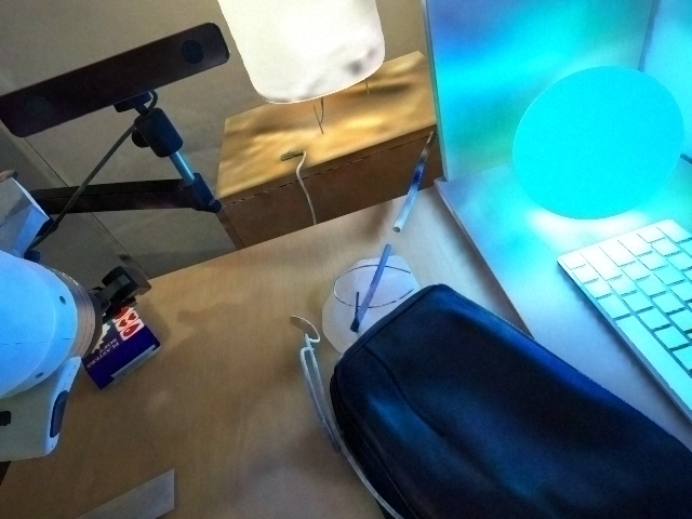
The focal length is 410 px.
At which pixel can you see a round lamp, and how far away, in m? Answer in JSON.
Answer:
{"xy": [606, 115], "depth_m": 0.338}

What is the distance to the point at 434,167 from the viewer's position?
2.744 feet

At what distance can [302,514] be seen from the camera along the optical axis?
319mm

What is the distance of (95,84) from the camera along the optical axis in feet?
1.003

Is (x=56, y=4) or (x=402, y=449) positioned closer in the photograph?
(x=402, y=449)

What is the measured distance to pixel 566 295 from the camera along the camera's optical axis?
0.377 meters

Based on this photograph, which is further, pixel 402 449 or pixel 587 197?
pixel 587 197

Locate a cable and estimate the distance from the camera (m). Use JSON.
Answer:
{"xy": [335, 449], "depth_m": 0.305}

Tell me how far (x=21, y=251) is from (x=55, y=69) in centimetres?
115.0

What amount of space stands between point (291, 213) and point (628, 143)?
2.052 ft

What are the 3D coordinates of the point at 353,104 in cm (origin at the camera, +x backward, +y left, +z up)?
(-93.7, -1.6, 35.8)

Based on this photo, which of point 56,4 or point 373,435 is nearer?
point 373,435

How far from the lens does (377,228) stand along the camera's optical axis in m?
0.534

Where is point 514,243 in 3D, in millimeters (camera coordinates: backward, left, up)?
(-438, -181, 17)

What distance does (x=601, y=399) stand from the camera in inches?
10.43

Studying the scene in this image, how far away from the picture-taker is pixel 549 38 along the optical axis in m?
0.439

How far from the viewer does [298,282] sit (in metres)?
0.503

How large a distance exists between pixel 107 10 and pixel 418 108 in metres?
0.891

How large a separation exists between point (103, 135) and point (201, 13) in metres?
0.499
